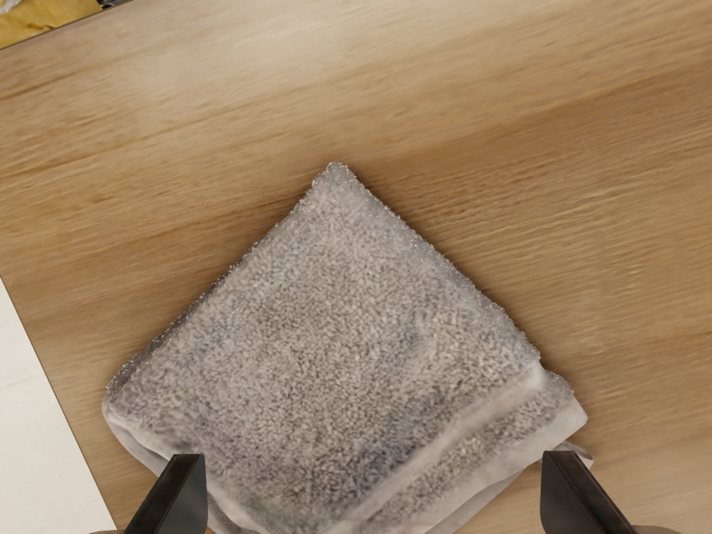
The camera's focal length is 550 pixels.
Would you say the point at column 64, row 460 is behind the point at column 627, row 217, depth-wise, from the camera's view? Return a boolean.
True
Find the distance between the point at column 201, row 3 and the camera. [inches]
10.0
What is the distance between the point at column 207, row 437 and the point at column 508, row 369, measured point to point (inches)?
6.1
Would you say the point at column 0, row 516 sits under 20 inches away from the camera? Return a boolean.
False
Where along the depth axis is the point at column 69, row 189, counting from the camera (inches)?
10.9
Quick one: depth of the point at column 207, row 437 (inches)?
11.0
